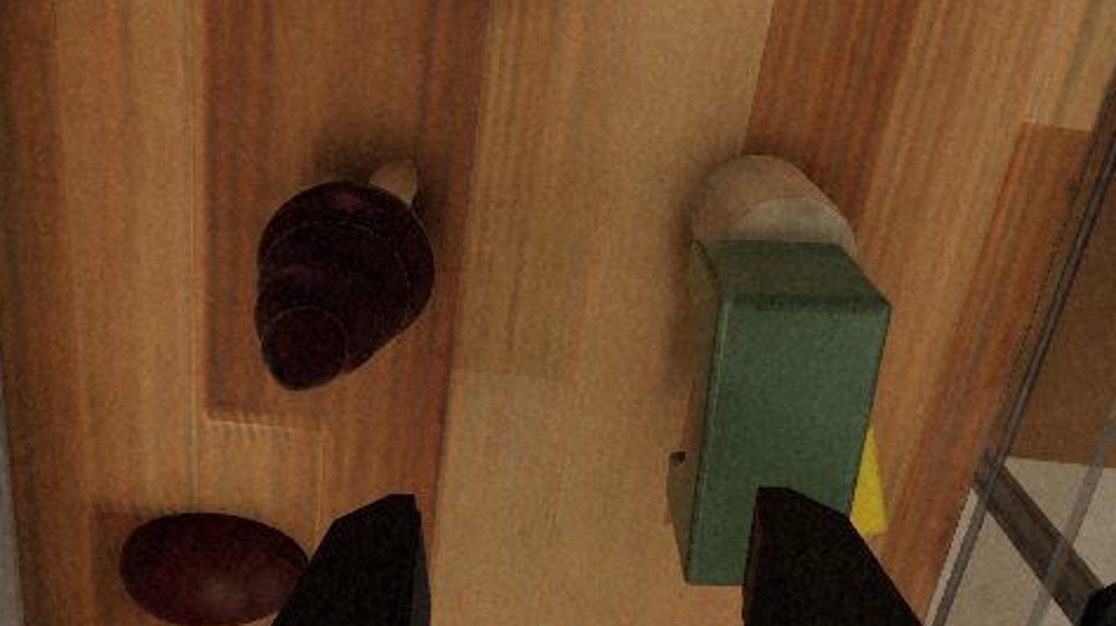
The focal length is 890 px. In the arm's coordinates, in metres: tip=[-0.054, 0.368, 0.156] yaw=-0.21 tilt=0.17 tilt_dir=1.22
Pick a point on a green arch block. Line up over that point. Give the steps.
Green arch block: pixel (771, 340)
Spot straight below the gripper: (566, 272)
Error right in the image ≈ 0.033 m
Error up in the image ≈ 0.012 m (measured in the arm's xy plane; from this camera angle, the point appears below the landing spot)
Image right, in the arm's axes = (cos(yaw), sin(yaw)) = (cos(-0.21), sin(-0.21)) = (0.978, -0.208)
Image up, in the arm's axes = (-sin(yaw), cos(yaw)) = (0.208, 0.978)
Move = error right × image right + error up × image up = 0.033 × (0.978, -0.208) + 0.012 × (0.208, 0.978) = (0.035, 0.005) m
Goal = tip + move = (-0.054, 0.368) + (0.035, 0.005) = (-0.019, 0.373) m
Length of the move = √(0.035² + 0.005²) = 0.035 m
Lined up before moving (within 0.02 m)? 0.035 ≥ 0.02, so no
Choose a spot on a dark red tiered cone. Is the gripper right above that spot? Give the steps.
Dark red tiered cone: pixel (309, 318)
Spot straight below the gripper: (566, 272)
Error right in the image ≈ -0.041 m
Error up in the image ≈ 0.021 m (measured in the arm's xy plane; from this camera angle, the point appears below the landing spot)
Image right, in the arm's axes = (cos(yaw), sin(yaw)) = (cos(-0.21), sin(-0.21)) = (0.978, -0.208)
Image up, in the arm's axes = (-sin(yaw), cos(yaw)) = (0.208, 0.978)
Move = error right × image right + error up × image up = -0.041 × (0.978, -0.208) + 0.021 × (0.208, 0.978) = (-0.036, 0.029) m
Goal = tip + move = (-0.054, 0.368) + (-0.036, 0.029) = (-0.090, 0.397) m
Length of the move = √((-0.036)² + 0.029²) = 0.046 m
Lined up (within 0.02 m)? 0.046 ≥ 0.02, so no
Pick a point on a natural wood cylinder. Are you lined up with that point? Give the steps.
Natural wood cylinder: pixel (738, 187)
Spot straight below the gripper: (566, 272)
Error right in the image ≈ 0.035 m
Error up in the image ≈ 0.026 m
Image right, in the arm's axes = (cos(yaw), sin(yaw)) = (cos(-0.21), sin(-0.21)) = (0.978, -0.208)
Image up, in the arm's axes = (-sin(yaw), cos(yaw)) = (0.208, 0.978)
Move = error right × image right + error up × image up = 0.035 × (0.978, -0.208) + 0.026 × (0.208, 0.978) = (0.040, 0.018) m
Goal = tip + move = (-0.054, 0.368) + (0.040, 0.018) = (-0.014, 0.386) m
Length of the move = √(0.040² + 0.018²) = 0.044 m
Lined up (within 0.02 m)? 0.044 ≥ 0.02, so no
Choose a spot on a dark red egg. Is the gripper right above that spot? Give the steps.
Dark red egg: pixel (156, 577)
Spot straight below the gripper: (566, 272)
Error right in the image ≈ -0.102 m
Error up in the image ≈ -0.076 m
Image right, in the arm's axes = (cos(yaw), sin(yaw)) = (cos(-0.21), sin(-0.21)) = (0.978, -0.208)
Image up, in the arm's axes = (-sin(yaw), cos(yaw)) = (0.208, 0.978)
Move = error right × image right + error up × image up = -0.102 × (0.978, -0.208) + (-0.076) × (0.208, 0.978) = (-0.116, -0.053) m
Goal = tip + move = (-0.054, 0.368) + (-0.116, -0.053) = (-0.170, 0.315) m
Length of the move = √((-0.116)² + (-0.053)²) = 0.128 m
Lined up (within 0.02 m)? 0.128 ≥ 0.02, so no
